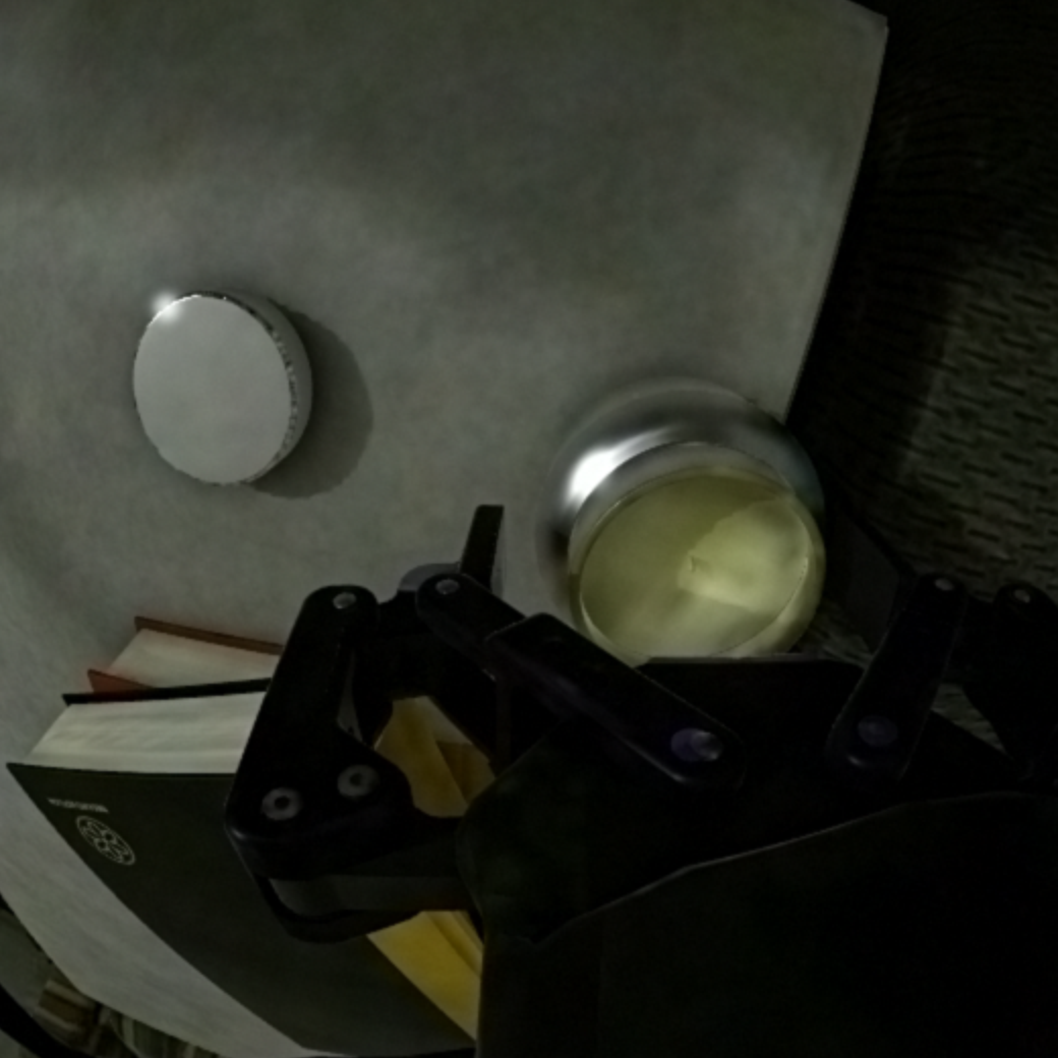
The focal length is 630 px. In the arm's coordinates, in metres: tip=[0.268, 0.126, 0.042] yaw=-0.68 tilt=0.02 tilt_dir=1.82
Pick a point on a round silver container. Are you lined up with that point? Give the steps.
Round silver container: pixel (234, 357)
Where the gripper would land: (656, 482)
Error right in the image ≈ -0.128 m
Error up in the image ≈ 0.042 m
Image right, in the arm's axes = (cos(yaw), sin(yaw)) = (cos(-0.68), sin(-0.68)) = (0.778, -0.629)
Image up, in the arm's axes = (-sin(yaw), cos(yaw)) = (0.629, 0.778)
Move = error right × image right + error up × image up = -0.128 × (0.778, -0.629) + 0.042 × (0.629, 0.778) = (-0.073, 0.113) m
New position = tip + move = (0.268, 0.126) + (-0.073, 0.113) = (0.195, 0.239) m
Length of the move = √((-0.073)² + 0.113²) = 0.135 m
Lined up (within 0.02 m)? 0.135 ≥ 0.02, so no
